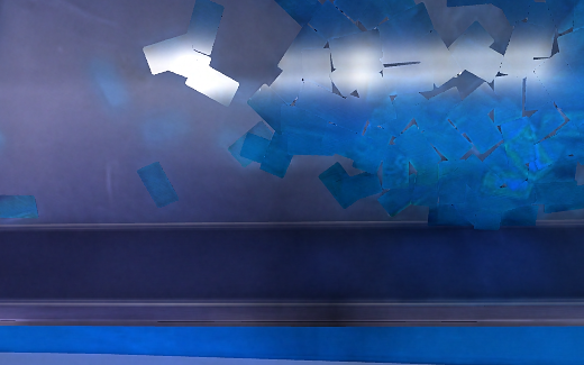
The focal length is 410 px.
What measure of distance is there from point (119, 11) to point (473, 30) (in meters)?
0.094

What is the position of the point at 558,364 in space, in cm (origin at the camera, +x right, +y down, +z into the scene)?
(8.9, 6.1, 13.5)

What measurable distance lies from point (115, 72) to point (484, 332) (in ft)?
0.455

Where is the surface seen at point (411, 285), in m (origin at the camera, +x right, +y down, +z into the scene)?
(0.032, 0.027, 0.108)

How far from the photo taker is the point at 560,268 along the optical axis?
109 millimetres

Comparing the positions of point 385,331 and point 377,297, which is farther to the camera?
point 385,331

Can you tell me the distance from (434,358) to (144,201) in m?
0.107

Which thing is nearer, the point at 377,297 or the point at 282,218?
the point at 377,297

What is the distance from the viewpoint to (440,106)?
11.1cm

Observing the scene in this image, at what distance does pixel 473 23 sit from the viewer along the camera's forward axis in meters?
0.104

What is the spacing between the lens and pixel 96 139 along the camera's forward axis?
0.401ft

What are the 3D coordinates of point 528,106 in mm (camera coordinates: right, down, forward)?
(64, -21, 109)

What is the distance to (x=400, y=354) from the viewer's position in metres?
0.137

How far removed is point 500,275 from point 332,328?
0.180 feet

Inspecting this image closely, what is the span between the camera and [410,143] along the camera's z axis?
114 millimetres

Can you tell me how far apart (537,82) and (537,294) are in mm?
56

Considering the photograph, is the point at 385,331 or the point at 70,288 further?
the point at 385,331

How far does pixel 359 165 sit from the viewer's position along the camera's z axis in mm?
117

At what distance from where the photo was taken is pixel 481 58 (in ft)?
0.349

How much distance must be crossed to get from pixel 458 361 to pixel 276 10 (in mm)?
124

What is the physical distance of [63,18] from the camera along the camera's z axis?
11.2cm
